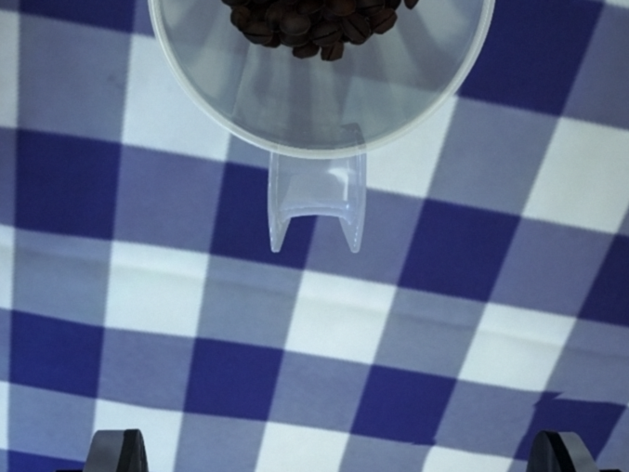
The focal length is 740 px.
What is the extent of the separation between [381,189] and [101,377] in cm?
15.7

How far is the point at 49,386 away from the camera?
0.342 metres

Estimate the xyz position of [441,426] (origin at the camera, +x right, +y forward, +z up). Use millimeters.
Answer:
(61, 360, -91)

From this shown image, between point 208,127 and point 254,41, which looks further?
point 208,127

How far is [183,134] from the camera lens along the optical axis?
0.281m

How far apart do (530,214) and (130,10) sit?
17.5 cm

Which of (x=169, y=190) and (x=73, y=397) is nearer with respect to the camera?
(x=169, y=190)

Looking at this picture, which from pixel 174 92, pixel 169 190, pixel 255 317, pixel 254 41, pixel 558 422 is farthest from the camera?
pixel 558 422

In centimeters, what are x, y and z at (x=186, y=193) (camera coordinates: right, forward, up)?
(-5.2, 29.4, 1.7)

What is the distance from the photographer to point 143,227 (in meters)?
0.301

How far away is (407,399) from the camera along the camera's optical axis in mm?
351

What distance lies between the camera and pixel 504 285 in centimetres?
32.0

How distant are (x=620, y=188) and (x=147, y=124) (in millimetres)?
188

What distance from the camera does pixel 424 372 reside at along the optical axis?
0.343 meters

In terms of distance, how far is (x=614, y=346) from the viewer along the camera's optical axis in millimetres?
338

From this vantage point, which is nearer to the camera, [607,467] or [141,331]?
[141,331]

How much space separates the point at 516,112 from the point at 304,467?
0.664ft

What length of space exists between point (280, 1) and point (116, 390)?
20.3 cm

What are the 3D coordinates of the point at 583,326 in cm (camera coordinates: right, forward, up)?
(11.9, 33.2, -4.0)

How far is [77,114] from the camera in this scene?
27.6 centimetres

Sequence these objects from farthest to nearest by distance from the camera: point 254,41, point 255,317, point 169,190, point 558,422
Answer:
point 558,422 → point 255,317 → point 169,190 → point 254,41

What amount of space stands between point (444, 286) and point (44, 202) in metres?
0.171

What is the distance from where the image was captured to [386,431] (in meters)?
0.360
